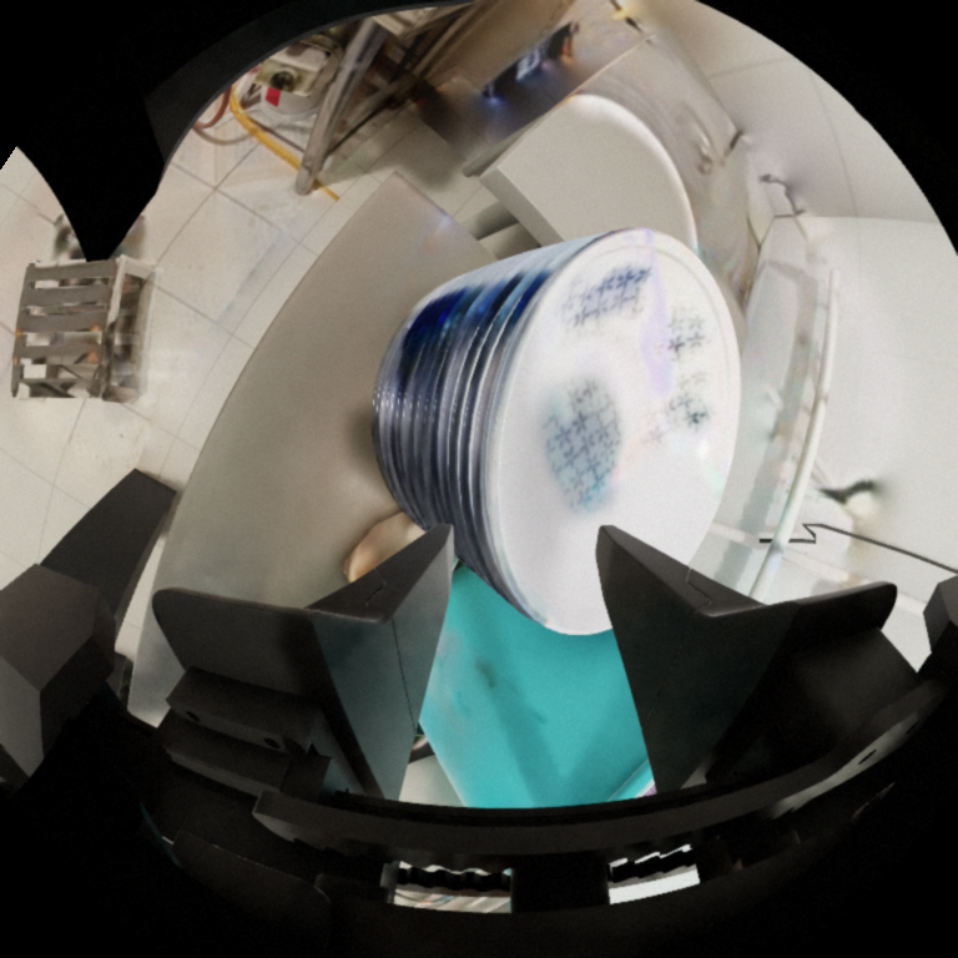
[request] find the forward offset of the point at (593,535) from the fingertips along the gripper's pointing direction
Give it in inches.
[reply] The remaining forward travel before the fingers are even with the point at (593,535) is 5.6 inches.
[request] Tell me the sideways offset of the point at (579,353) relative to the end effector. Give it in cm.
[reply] Lining my fingers up with the point at (579,353) takes a sideways move of 4.2 centimeters to the right.
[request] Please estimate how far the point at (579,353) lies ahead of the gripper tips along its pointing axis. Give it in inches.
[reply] Looking down the gripper's axis, the fingertips are behind the point at (579,353) by 5.7 inches.
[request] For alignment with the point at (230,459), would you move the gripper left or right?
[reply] The point at (230,459) lies to the gripper's left.
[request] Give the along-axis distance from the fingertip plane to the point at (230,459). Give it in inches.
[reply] The forward offset of the point at (230,459) from the gripper's fingertips along the gripper's pointing direction is 6.1 inches.
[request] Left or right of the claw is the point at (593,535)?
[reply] The point at (593,535) is positioned to the gripper's right.
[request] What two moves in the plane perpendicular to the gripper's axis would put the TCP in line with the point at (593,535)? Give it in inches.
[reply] The alignment correction needed for the point at (593,535) in the tool frame is 2.4 inches to the right and 3.1 inches down.
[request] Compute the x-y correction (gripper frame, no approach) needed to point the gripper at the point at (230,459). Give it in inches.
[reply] The sideways and vertical offset from the gripper's axis to the point at (230,459) is 8.7 inches to the left and 1.1 inches down.
